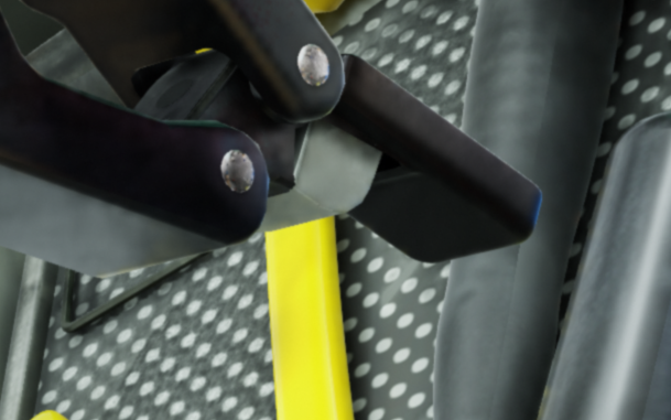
> Which is further off, the thin black hex key at <64, 321> or point <517, 267>?
thin black hex key at <64, 321>
> Which object lies further away from the lens, point <298, 337> or point <64, 126>?
point <298, 337>
> Is it point <431, 43> or point <482, 373> that's closer to the camera?
point <482, 373>
> how far behind the yellow handled pliers at <299, 361>, depth-wise, is point <14, 34>, in millimetres? Just the number.
111
> Estimate, in the real 3D scene, the distance from point <431, 43> to the yellow handled pliers at <299, 361>. Give it in millimetres. Just the number.
72
> Point <520, 146>: less than 400 mm from camera?
No.
